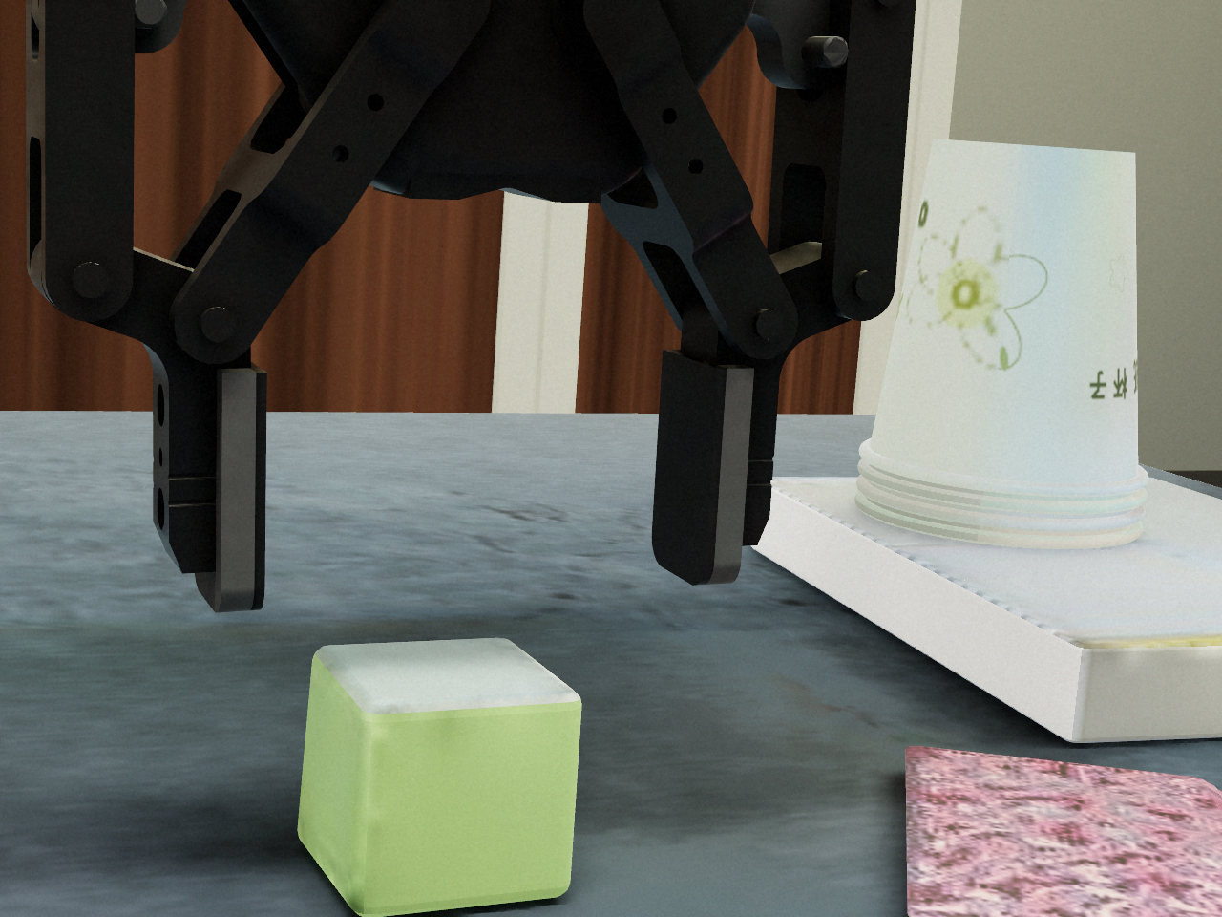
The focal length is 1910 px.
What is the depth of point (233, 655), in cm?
43.1
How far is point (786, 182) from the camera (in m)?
0.330
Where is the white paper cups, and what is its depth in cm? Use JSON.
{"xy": [1044, 283], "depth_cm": 49.1}
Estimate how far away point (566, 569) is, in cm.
53.5
